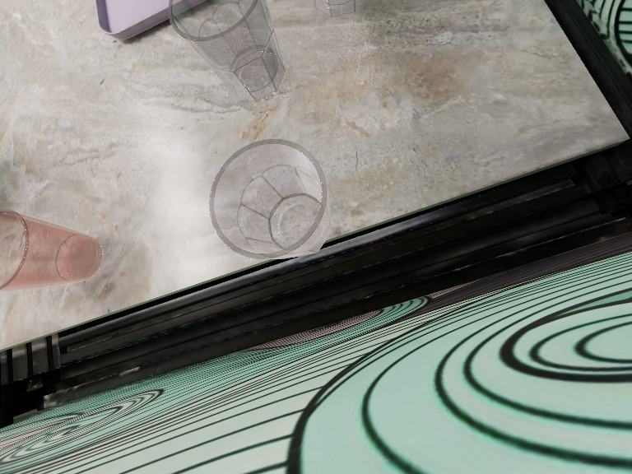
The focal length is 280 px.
Input: Say the depth of the clear small glass near (285, 217). Answer in centimeters.
Output: 26.8 centimeters
Input: Say how far the spot at pixel (111, 212) is from the clear small glass near (285, 217). Answer in centimeters.
Output: 21.6 centimeters
Input: Give the depth of the spot at pixel (88, 378) relative to the camera. Answer in centimeters.
Output: 36.4 centimeters
Input: How far is the spot at pixel (68, 119) from where the picture was taken? Answer in centimeters.
Output: 36.3 centimeters
Input: Quick one: the spot at pixel (225, 399) or the spot at pixel (369, 267), which is farther out from the camera?
Output: the spot at pixel (369, 267)
Input: So how far away from us is the spot at pixel (186, 428) in this picture? Answer in centimeters.
Output: 11.5 centimeters
Input: Which is nearest the camera out of the spot at pixel (111, 212) and the spot at pixel (26, 406)?
Output: the spot at pixel (111, 212)
